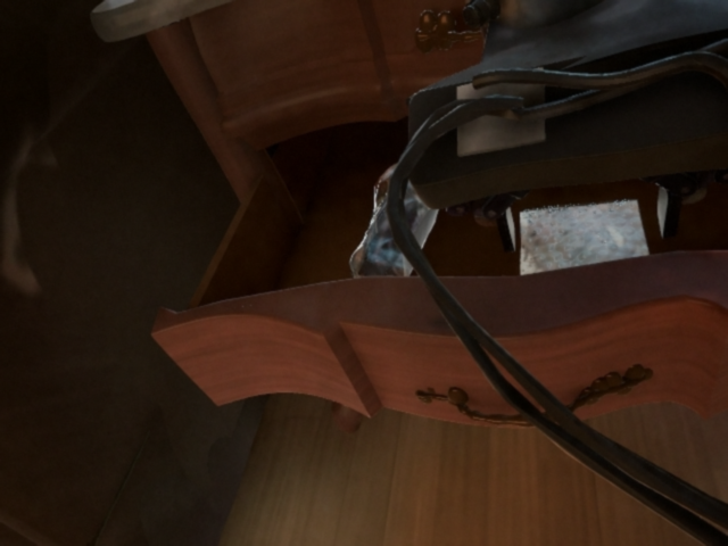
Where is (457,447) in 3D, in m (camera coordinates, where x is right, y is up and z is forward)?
(0.115, -0.214, 0.660)

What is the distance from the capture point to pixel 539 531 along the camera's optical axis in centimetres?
56.8

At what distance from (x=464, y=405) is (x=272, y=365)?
132mm

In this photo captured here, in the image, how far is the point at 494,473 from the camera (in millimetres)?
625

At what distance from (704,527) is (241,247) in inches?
14.16

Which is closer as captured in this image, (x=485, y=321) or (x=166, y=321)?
(x=485, y=321)

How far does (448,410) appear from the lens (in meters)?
0.319

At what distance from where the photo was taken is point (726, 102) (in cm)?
15.4

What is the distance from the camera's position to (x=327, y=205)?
521mm

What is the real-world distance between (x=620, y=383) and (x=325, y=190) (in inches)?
13.42

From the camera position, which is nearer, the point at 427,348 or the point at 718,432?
the point at 427,348

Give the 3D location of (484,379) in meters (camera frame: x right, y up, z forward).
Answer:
(0.063, -0.056, 0.282)

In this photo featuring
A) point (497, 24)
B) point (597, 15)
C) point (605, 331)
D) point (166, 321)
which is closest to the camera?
point (597, 15)

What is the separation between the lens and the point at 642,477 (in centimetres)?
9.7

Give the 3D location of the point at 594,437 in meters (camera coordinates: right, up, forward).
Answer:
(0.044, -0.032, 0.104)

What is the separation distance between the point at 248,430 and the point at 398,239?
649 mm

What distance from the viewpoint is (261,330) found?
0.328 meters

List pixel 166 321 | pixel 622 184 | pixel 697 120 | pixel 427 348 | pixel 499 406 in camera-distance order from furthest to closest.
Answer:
pixel 622 184 > pixel 166 321 > pixel 499 406 > pixel 427 348 > pixel 697 120

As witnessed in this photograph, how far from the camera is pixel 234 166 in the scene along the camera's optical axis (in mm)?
442

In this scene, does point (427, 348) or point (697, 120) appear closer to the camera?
point (697, 120)

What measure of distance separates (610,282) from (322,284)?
0.155m

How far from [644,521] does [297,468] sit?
1.327ft

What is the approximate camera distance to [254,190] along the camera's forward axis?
17.34 inches
